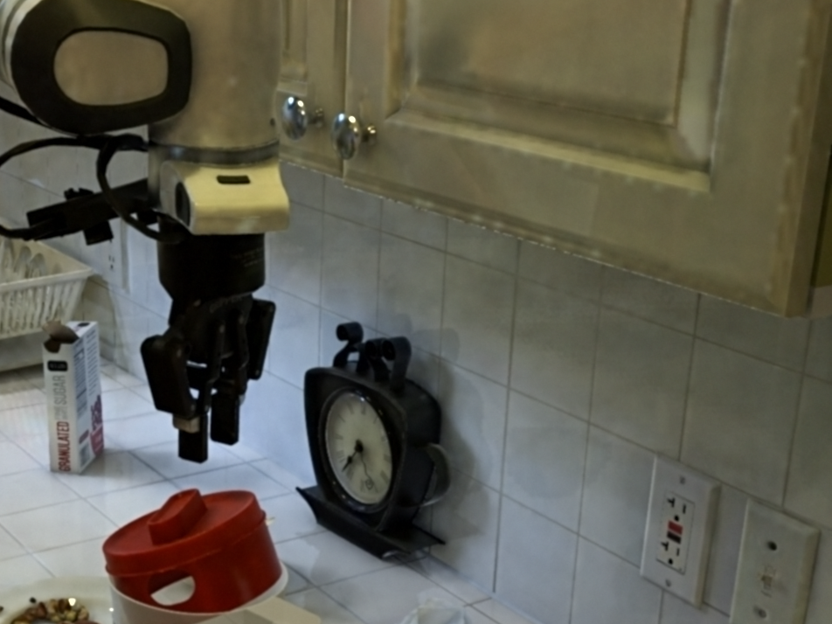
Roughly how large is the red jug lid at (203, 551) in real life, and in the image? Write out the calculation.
Real size ~ 11.7 cm
Endpoints: (112, 578), (269, 532)
Size in pixels = sqrt((269 - 112)**2 + (578 - 532)**2) = 164 px
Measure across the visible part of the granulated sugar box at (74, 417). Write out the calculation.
Real size ~ 18.9 cm
Endpoints: (69, 321), (77, 474)
Size in pixels = sqrt((77 - 69)**2 + (474 - 321)**2) = 153 px
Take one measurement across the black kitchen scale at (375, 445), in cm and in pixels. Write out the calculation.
Real size ~ 23.8 cm
Endpoints: (368, 553), (384, 337)
Size in pixels = sqrt((384 - 368)**2 + (553 - 337)**2) = 217 px
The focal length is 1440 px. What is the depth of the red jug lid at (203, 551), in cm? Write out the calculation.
Distance from the camera = focal length * real size / size in pixels = 1440 * 11.7 / 164 = 102.7 cm
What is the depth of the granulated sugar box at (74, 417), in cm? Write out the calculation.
Distance from the camera = focal length * real size / size in pixels = 1440 * 18.9 / 153 = 177.9 cm
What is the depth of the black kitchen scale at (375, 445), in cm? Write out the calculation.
Distance from the camera = focal length * real size / size in pixels = 1440 * 23.8 / 217 = 157.9 cm
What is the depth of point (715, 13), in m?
0.717
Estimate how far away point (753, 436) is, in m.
1.135
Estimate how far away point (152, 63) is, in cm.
87.9
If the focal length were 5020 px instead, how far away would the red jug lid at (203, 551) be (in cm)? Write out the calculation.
Distance from the camera = focal length * real size / size in pixels = 5020 * 11.7 / 164 = 358.1 cm
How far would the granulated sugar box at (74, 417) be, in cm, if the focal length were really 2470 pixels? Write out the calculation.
Distance from the camera = focal length * real size / size in pixels = 2470 * 18.9 / 153 = 305.1 cm
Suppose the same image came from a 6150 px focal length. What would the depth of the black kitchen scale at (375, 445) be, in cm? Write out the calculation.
Distance from the camera = focal length * real size / size in pixels = 6150 * 23.8 / 217 = 674.5 cm
